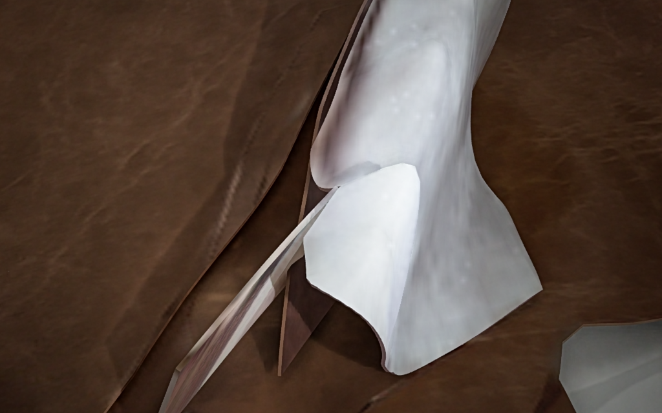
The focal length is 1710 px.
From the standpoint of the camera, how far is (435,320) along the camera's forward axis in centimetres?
43.8

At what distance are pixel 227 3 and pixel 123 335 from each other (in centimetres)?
12.8

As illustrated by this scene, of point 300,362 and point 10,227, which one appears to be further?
point 10,227

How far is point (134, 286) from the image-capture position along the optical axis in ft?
1.508

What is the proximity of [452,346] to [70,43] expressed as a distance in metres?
0.168

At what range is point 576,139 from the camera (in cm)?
50.1

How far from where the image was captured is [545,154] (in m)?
0.494

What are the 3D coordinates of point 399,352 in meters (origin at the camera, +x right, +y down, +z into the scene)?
(0.017, 0.037, 0.428)

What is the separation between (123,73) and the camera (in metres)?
0.516

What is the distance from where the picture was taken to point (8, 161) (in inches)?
19.78

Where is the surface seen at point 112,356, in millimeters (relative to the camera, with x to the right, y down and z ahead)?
(-57, 39, 443)

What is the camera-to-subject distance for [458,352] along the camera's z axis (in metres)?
0.438

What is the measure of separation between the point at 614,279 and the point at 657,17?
0.377 ft

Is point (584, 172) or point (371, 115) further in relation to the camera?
point (584, 172)

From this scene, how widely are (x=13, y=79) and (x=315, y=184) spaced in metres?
0.128

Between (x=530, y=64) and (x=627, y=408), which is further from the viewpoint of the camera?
(x=530, y=64)

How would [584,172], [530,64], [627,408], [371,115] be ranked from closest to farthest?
1. [371,115]
2. [627,408]
3. [584,172]
4. [530,64]

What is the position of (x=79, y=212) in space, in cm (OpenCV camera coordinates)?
(-7.1, 0.2, 48.2)

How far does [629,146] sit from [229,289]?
0.419 ft

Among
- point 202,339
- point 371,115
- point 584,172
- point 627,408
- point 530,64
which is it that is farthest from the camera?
point 530,64

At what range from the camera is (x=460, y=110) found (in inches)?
17.35

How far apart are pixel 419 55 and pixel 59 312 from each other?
0.393ft

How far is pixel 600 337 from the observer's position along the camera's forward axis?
47.1cm
